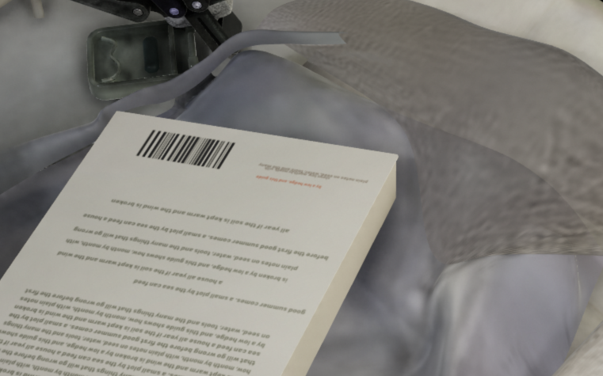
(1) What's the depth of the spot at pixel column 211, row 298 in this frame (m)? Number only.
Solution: 0.876
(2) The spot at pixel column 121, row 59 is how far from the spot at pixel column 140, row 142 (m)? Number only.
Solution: 0.186
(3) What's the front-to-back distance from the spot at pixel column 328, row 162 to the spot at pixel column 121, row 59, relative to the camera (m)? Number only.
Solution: 0.207
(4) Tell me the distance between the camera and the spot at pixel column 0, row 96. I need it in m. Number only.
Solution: 1.132
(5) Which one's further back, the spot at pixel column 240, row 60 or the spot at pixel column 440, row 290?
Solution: spot at pixel column 240, row 60
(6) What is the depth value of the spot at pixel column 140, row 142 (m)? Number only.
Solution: 0.957
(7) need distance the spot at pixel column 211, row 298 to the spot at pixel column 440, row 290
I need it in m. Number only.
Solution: 0.096
